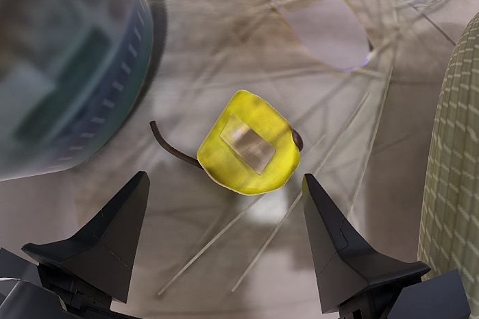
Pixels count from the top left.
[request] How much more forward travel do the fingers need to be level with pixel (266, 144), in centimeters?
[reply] 2.3
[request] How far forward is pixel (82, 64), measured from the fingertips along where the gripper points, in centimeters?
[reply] 1.2
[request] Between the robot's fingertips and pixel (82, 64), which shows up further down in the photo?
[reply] the robot's fingertips
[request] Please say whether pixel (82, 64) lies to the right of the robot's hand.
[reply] no
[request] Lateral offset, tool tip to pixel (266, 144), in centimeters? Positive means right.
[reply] +2.5
